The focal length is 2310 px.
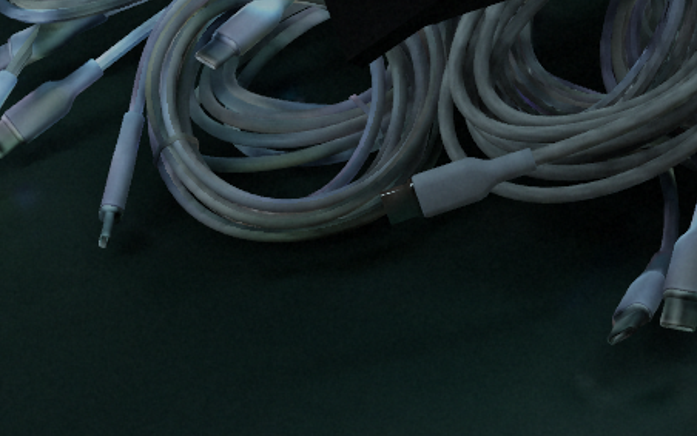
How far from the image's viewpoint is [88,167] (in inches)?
24.28

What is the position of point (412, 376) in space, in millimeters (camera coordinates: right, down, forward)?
(15, 36, 533)

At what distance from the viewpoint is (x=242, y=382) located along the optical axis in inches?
21.27

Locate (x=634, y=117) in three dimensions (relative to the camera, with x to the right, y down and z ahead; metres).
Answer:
(0.065, -0.023, 0.523)

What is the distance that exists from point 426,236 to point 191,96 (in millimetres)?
85

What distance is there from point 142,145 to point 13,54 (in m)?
0.046

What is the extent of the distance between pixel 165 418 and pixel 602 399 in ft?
0.329

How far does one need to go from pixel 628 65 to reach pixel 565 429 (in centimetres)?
11.6

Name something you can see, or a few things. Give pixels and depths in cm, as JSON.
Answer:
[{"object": "white coiled cable", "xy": [520, 154], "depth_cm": 52.4}, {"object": "white coil", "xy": [326, 210], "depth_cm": 56.9}]

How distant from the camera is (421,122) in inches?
22.65

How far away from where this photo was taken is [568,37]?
63.0cm

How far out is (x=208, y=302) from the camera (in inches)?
22.24

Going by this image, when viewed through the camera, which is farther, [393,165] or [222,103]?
[222,103]

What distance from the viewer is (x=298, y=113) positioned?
60.1cm

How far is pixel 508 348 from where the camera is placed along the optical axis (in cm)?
53.6

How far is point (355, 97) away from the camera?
600 mm
